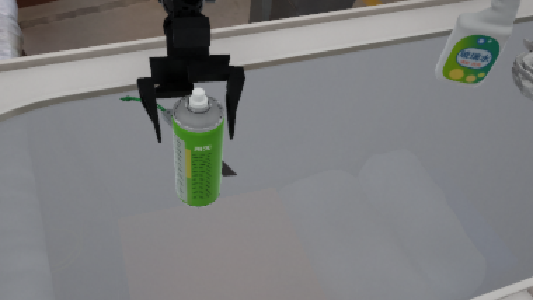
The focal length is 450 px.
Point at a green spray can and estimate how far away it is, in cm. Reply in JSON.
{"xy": [202, 139], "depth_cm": 53.9}
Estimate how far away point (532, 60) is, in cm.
85.6
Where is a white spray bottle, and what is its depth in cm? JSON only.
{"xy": [463, 66], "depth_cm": 82.8}
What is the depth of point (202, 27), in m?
0.502
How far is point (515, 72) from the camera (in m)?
0.887
